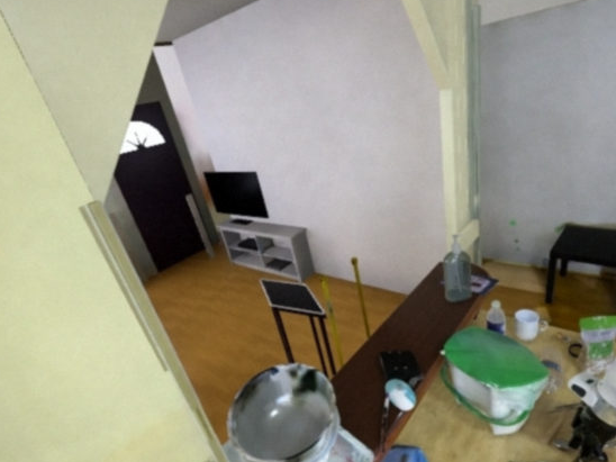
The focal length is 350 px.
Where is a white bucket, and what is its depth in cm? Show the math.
Pixel: (488, 360)
Opposite edges: (465, 406), (518, 342)
Apparent span = √((518 - 465)² + (406 - 342)²) = 83 px
Actual span ≈ 24.9 cm
Distance from the camera = focal length · actual span / apparent span = 350 · 24.9 / 83 = 105.0 cm
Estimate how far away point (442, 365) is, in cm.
115.0
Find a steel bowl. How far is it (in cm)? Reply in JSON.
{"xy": [265, 426], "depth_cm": 88.4}
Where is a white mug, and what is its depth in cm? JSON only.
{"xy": [525, 316], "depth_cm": 137.9}
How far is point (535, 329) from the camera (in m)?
1.320
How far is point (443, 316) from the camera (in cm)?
132.4
